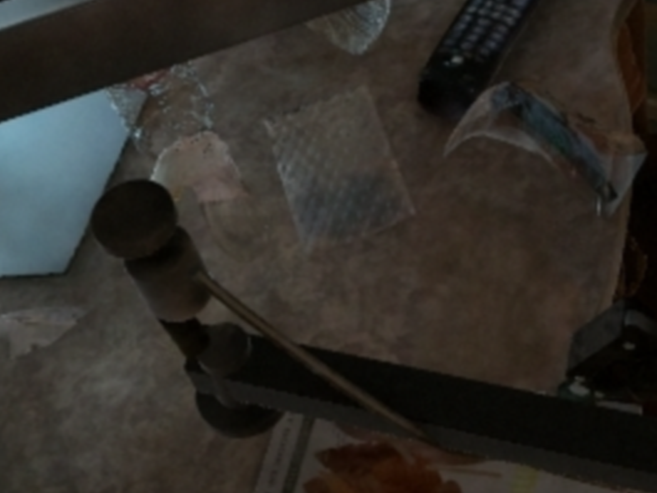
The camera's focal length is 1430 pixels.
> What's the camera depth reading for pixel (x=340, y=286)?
988 millimeters.
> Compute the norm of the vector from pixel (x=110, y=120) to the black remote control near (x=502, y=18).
309 millimeters.
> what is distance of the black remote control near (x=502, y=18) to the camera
1058 millimeters.
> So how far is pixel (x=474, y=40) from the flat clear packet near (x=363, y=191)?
139 millimeters.
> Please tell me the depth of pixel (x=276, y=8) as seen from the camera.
463 millimeters.
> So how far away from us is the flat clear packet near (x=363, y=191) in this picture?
1017 millimeters.
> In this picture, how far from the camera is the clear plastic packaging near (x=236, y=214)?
1020 millimeters.
